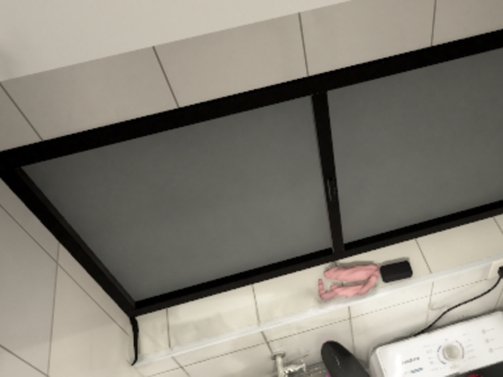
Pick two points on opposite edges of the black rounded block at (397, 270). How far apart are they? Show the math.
True span ~ 10.8 cm
Endpoints: (380, 274), (411, 268)
Span in the image = sqrt((411 - 380)**2 + (274 - 268)**2) = 32 px
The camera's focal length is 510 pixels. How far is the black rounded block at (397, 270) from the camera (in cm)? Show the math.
Distance = focal length * true span / span in the image = 510 * 10.8 / 32 = 172.1 cm
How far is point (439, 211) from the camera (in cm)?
184.1
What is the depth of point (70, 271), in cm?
141.2
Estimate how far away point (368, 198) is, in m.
1.667
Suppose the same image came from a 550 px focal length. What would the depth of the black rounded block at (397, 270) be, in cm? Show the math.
Distance = focal length * true span / span in the image = 550 * 10.8 / 32 = 185.6 cm
